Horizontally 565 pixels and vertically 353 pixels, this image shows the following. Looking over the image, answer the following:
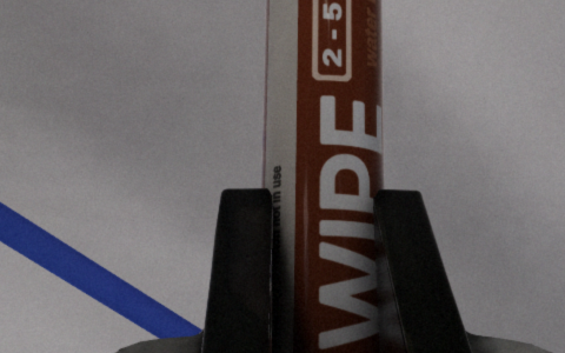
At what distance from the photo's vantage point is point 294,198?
0.340 feet

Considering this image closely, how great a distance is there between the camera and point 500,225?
440 mm

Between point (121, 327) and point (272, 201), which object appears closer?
point (272, 201)

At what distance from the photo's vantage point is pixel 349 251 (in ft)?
0.334

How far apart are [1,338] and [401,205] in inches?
17.17

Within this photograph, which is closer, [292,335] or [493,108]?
[292,335]

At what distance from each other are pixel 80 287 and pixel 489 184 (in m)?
0.240

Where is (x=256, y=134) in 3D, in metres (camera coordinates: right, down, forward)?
(-0.014, -0.021, 0.400)

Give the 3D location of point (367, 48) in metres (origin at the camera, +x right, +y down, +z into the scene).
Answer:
(0.012, -0.018, 0.110)

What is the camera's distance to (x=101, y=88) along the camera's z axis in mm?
382

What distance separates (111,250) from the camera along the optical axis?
17.50 inches

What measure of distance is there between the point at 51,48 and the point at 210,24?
0.252ft

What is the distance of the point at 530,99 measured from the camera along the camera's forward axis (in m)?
0.392

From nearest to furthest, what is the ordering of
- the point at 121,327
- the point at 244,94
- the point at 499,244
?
the point at 244,94
the point at 499,244
the point at 121,327

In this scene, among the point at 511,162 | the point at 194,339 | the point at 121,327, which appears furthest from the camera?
the point at 121,327

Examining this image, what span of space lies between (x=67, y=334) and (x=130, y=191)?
122 millimetres

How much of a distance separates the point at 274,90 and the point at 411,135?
301 millimetres

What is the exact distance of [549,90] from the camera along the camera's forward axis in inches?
15.31

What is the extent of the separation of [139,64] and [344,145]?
285 mm

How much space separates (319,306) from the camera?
10.0cm

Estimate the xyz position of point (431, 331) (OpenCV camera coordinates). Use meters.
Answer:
(0.016, 0.017, 0.085)

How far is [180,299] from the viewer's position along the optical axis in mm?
469

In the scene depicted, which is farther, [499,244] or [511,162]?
[499,244]
